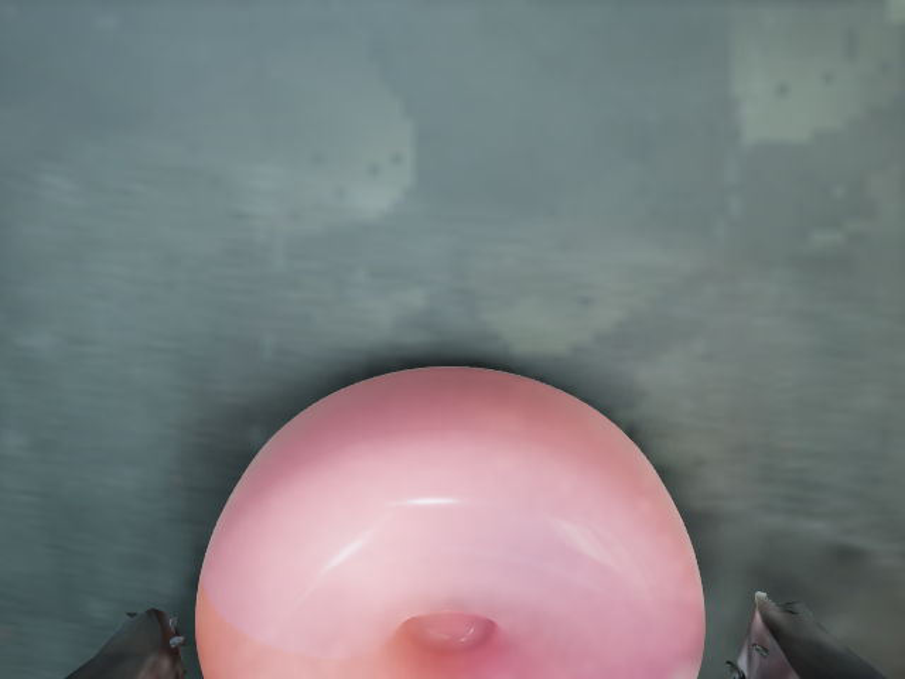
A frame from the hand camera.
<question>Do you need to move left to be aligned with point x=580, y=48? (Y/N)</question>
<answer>N</answer>
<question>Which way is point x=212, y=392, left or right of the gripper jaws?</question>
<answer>My answer: left.</answer>
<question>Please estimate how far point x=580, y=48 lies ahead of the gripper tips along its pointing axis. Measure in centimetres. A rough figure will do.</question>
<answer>It's 1 cm.</answer>
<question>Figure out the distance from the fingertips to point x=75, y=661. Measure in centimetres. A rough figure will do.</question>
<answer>Something like 6 cm.</answer>
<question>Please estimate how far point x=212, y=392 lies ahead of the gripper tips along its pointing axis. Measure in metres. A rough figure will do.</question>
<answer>Around 0.01 m forward.</answer>
